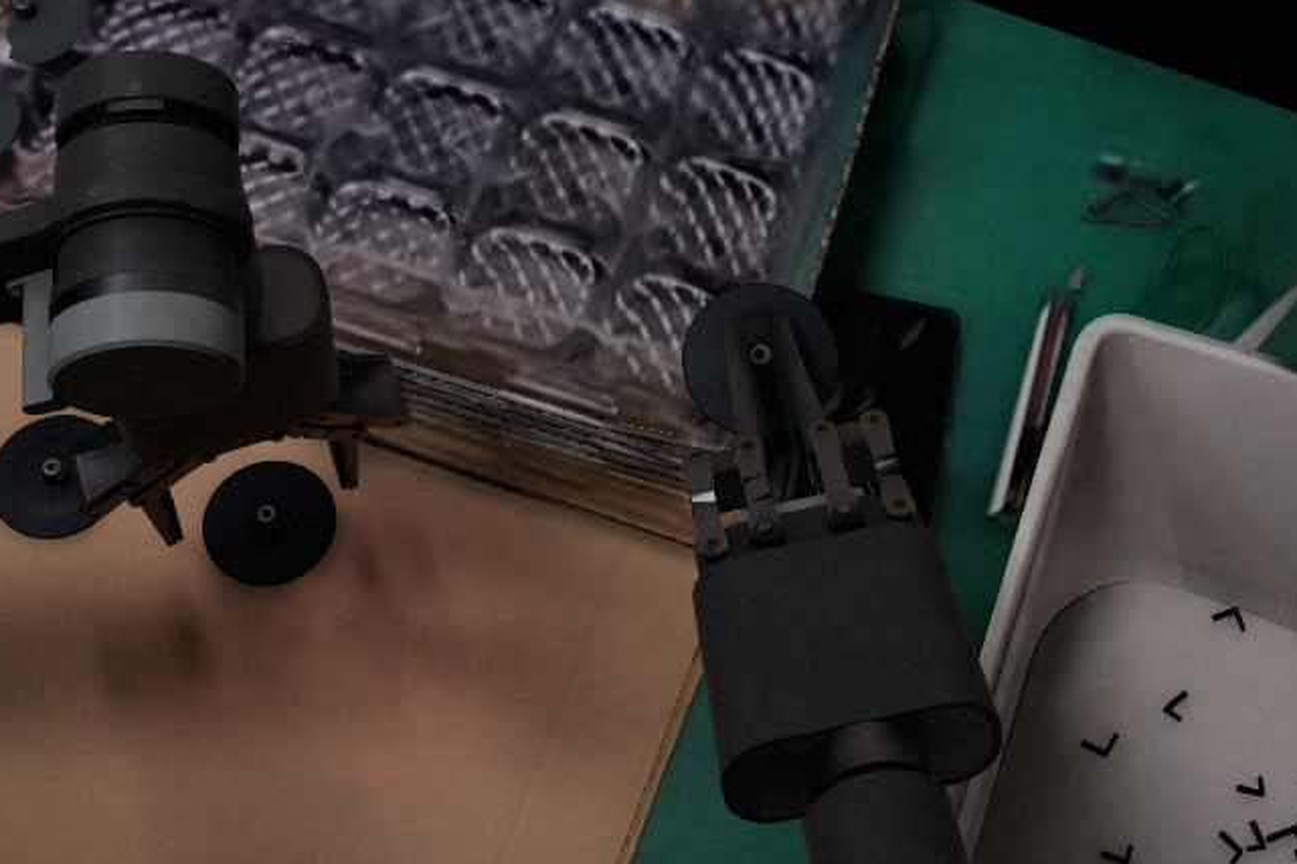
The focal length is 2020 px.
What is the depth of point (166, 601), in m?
0.962
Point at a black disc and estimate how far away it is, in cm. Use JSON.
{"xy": [253, 521], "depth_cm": 98.0}
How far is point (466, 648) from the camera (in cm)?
96.4
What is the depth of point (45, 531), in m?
0.969
